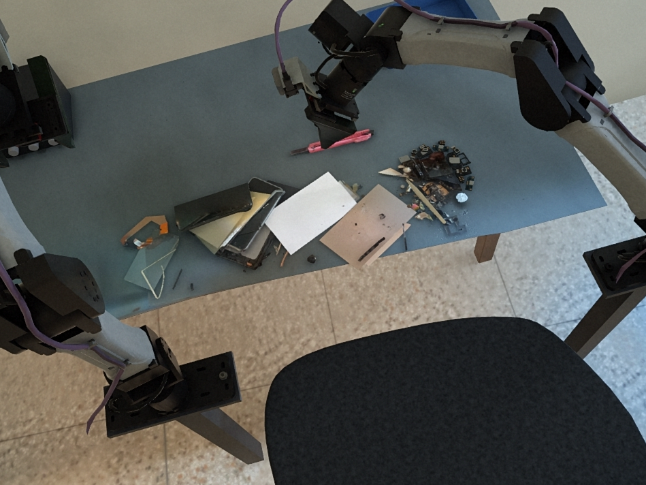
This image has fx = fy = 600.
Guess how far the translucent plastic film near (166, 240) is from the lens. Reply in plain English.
Somewhere near 1.068 m.
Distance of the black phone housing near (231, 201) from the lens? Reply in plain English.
1.062 m, roughly.
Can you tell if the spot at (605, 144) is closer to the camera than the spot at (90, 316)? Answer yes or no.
no
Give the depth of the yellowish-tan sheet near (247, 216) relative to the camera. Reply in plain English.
The camera is 1.052 m from the yellowish-tan sheet near (247, 216).
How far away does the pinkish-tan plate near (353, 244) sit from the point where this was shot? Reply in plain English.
1.026 m, roughly.
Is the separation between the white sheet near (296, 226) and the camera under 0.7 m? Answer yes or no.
no
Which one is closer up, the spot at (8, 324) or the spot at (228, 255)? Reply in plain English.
Looks like the spot at (8, 324).
